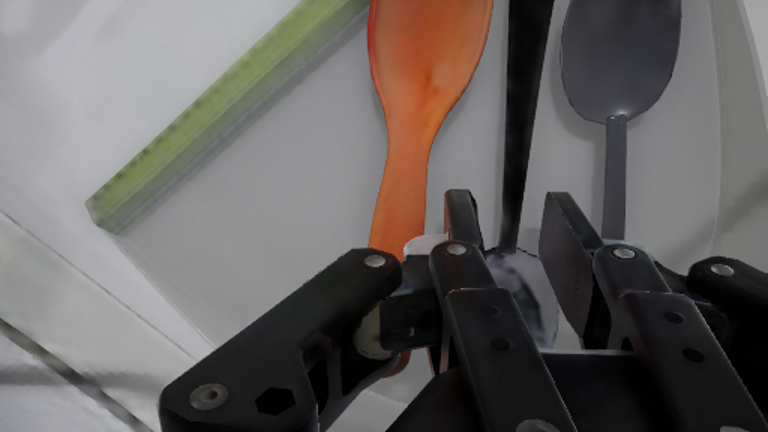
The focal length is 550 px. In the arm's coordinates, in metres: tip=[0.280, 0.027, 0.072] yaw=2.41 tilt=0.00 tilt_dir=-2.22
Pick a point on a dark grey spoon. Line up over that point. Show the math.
Dark grey spoon: pixel (605, 36)
Going straight down, the gripper lands at: (496, 192)
Gap right in the image ~ 0.027 m
Gap up in the image ~ 0.051 m
Image right, in the arm's axes = (cos(yaw), sin(yaw)) = (cos(2.41), sin(2.41)) = (-0.744, 0.668)
Image up, in the arm's axes = (-sin(yaw), cos(yaw)) = (-0.668, -0.744)
Move = gap right * image right + gap up * image up = 0.027 * (-0.744, 0.668) + 0.051 * (-0.668, -0.744) = (-0.054, -0.020) m
New position = tip + move = (0.280, 0.027) + (-0.054, -0.020) = (0.226, 0.007) m
Distance to move = sqrt((-0.054)**2 + (-0.020)**2) = 0.058 m
Already lined up (within 0.02 m)? 0.058 >= 0.02, so no
